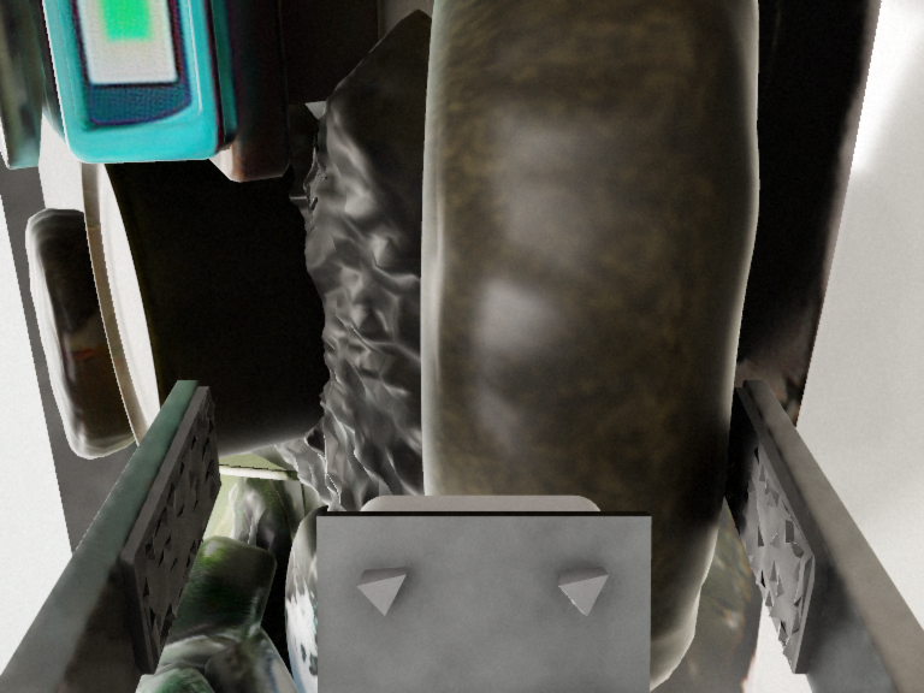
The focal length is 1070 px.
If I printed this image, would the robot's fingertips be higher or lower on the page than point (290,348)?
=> In the image, the robot's fingertips appear lower than point (290,348).
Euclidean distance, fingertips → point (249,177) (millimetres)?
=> It's 313 millimeters.
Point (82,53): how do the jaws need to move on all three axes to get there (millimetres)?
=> It needs 156 millimeters left, 17 millimeters up and 268 millimeters forward.
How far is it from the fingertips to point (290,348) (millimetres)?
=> About 389 millimeters from point (290,348).
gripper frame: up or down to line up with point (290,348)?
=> In the end effector's frame, the vertical direction toward point (290,348) is down.
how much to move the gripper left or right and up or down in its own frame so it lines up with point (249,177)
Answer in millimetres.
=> The alignment correction needed for point (249,177) in the gripper's own frame is 98 millimeters left and 44 millimeters down.
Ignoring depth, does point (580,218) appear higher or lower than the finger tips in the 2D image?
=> Point (580,218) is higher in the 2D image.
